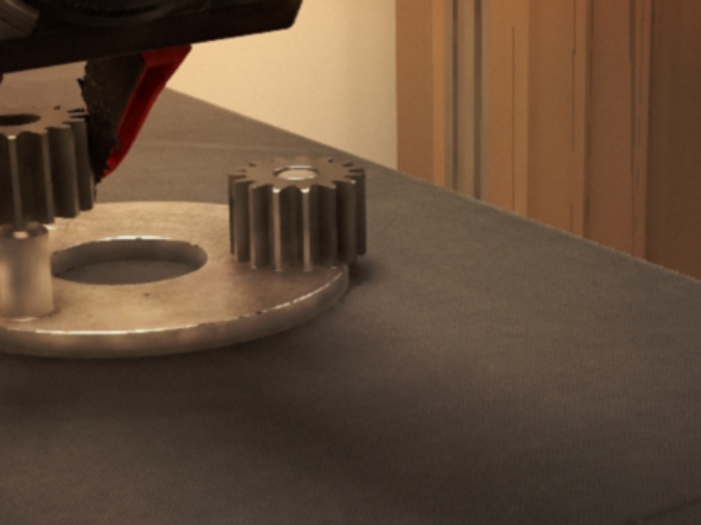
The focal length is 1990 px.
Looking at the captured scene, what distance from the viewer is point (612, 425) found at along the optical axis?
49.9 cm

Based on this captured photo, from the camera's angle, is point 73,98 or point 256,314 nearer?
point 256,314

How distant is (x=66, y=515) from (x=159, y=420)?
0.06m

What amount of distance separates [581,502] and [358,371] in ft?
0.34

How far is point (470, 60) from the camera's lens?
67.91 inches

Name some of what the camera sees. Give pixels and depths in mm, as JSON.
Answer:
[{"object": "silver gear", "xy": [295, 209], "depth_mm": 599}, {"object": "silver plate", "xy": [8, 299], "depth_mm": 561}]

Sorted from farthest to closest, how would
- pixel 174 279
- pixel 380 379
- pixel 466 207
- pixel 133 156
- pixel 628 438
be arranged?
pixel 133 156, pixel 466 207, pixel 174 279, pixel 380 379, pixel 628 438

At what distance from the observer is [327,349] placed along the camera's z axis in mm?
557

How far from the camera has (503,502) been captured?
1.494 ft

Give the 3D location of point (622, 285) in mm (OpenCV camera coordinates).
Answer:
(83, 7, 609)

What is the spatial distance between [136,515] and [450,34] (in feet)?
4.30

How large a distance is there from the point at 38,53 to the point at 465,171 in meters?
1.29

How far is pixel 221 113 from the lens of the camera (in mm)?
846

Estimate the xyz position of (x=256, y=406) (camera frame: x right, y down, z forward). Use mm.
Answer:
(-24, 37, 516)

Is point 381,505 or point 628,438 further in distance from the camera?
point 628,438

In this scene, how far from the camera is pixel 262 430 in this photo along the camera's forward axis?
1.638ft

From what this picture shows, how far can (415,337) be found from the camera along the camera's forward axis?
565 millimetres

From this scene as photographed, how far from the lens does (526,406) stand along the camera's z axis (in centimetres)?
51.3
